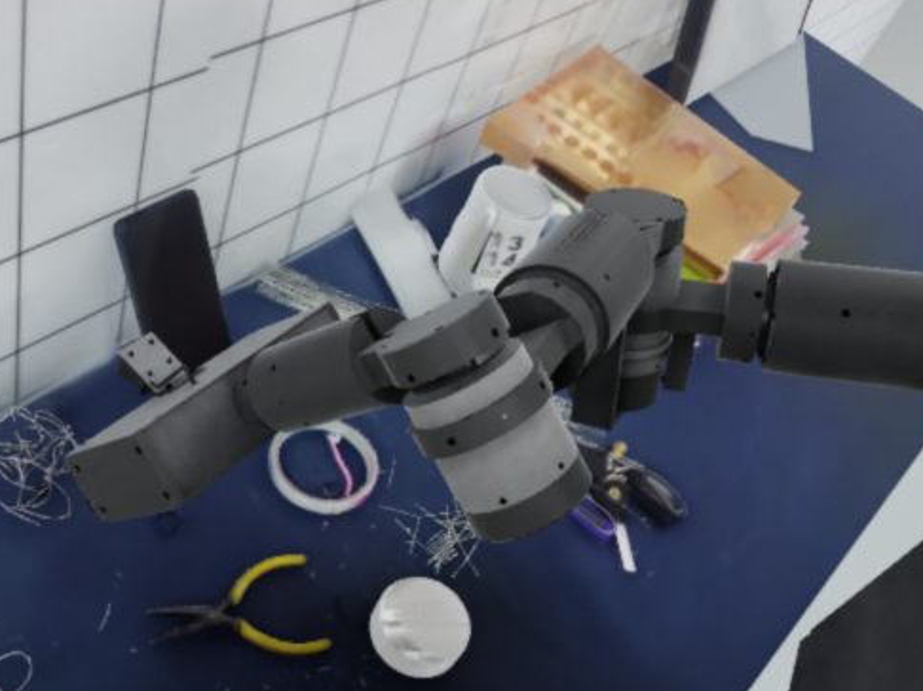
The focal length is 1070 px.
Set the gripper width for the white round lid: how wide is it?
0.070 meters.

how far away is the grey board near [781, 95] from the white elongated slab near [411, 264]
0.743 meters.

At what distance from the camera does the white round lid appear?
0.760 meters.

